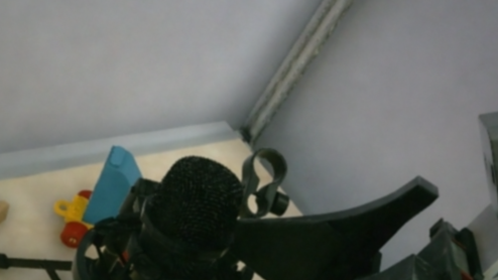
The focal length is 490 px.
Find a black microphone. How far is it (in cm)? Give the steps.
Pixel: (189, 231)
Edges: (176, 274), (203, 157)
Span in pixels = √((203 - 176)² + (274 - 157)²) = 120 px
True span ≈ 6.1 cm
Depth = focal length × true span / span in pixels = 490 × 6.1 / 120 = 24.9 cm
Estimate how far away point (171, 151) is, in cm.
69.6
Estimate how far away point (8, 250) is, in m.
0.486
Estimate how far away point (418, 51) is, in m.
0.625
